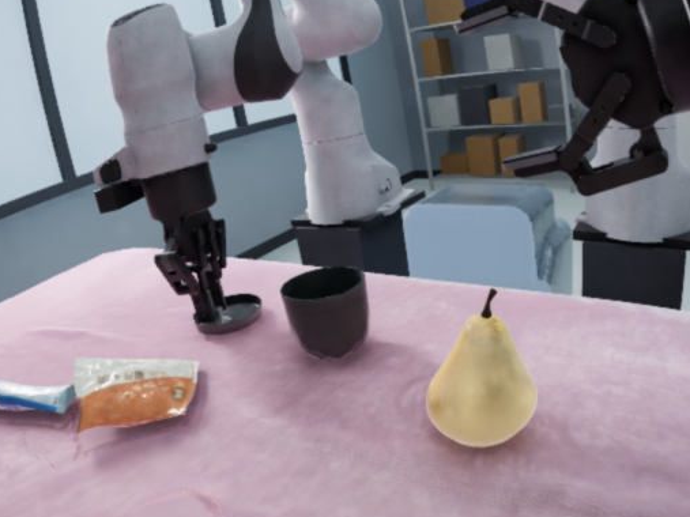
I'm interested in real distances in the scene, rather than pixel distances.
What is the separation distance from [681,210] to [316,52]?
0.593 metres

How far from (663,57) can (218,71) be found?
431 millimetres

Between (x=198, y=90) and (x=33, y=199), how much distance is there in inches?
77.60

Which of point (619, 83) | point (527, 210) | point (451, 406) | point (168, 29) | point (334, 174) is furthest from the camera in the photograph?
point (334, 174)

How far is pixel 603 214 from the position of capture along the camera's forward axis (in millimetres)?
619

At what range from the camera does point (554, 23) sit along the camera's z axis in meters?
0.257

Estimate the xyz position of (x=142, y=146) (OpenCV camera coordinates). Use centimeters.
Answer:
(-19.7, -11.4, 47.5)

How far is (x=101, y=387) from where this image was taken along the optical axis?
0.400 meters

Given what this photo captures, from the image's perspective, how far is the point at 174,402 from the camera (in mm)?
400

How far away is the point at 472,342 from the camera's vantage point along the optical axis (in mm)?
301

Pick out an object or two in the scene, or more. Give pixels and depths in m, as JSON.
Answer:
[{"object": "yellow pear", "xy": [502, 392], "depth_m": 0.290}, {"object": "black container", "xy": [320, 316], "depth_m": 0.422}]

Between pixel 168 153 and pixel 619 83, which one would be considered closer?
pixel 619 83

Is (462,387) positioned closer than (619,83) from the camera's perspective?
No

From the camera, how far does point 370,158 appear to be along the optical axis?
0.885 metres

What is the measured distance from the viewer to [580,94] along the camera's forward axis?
27.0 cm

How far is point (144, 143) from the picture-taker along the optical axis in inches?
18.62

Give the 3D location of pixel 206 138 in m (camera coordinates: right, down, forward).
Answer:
(-0.141, -0.126, 0.510)

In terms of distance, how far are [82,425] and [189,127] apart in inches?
11.69
